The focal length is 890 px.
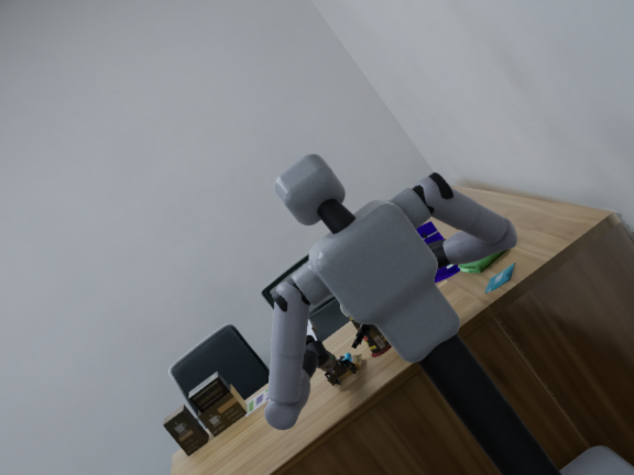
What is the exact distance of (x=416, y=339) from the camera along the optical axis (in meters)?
2.24

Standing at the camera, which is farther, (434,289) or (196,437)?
(196,437)

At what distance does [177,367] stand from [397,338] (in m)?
2.20

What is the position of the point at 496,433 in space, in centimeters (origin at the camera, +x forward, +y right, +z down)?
(231.3, 46.3, 50.6)

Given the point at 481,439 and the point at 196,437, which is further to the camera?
the point at 196,437

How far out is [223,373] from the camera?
13.875 feet

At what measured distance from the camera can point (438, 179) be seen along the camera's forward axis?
2.25m

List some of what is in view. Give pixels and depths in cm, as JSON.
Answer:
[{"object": "brown tea box", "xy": [222, 409], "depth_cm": 317.4}, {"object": "upright brown box", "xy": [185, 434], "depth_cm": 318.1}]

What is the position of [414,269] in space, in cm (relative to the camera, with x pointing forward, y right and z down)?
(219.5, 23.9, 8.0)

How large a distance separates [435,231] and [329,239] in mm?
878

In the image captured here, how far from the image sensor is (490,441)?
2325mm

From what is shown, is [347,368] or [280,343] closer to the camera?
[280,343]

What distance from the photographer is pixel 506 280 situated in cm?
267.8

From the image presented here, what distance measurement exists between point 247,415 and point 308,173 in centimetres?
125.8

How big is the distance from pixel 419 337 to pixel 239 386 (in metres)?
2.12

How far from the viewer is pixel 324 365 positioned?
2647 millimetres

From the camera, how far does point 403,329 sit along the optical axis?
223.5cm

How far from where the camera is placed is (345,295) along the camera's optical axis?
218.7 cm
